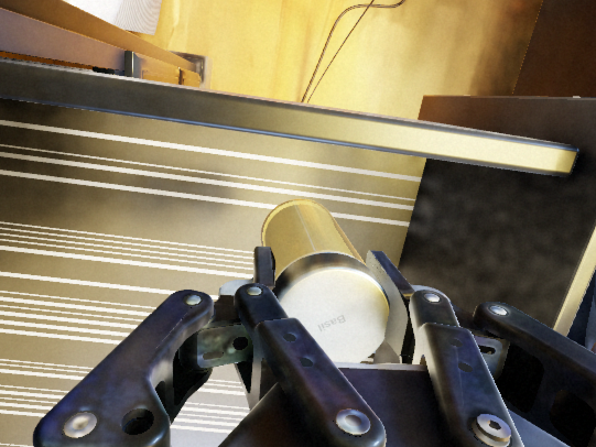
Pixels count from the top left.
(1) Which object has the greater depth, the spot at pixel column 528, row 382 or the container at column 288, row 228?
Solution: the container at column 288, row 228
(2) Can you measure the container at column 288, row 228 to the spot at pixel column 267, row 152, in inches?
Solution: 5.4 in
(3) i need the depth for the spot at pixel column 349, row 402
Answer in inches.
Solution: 3.0 in
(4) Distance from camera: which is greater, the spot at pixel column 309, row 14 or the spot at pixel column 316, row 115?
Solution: the spot at pixel column 309, row 14
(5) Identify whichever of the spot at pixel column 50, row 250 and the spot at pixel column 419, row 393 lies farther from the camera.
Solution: the spot at pixel column 50, row 250
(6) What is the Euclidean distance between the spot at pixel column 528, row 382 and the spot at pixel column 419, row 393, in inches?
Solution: 2.1 in
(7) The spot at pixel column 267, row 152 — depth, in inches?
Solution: 11.8 in
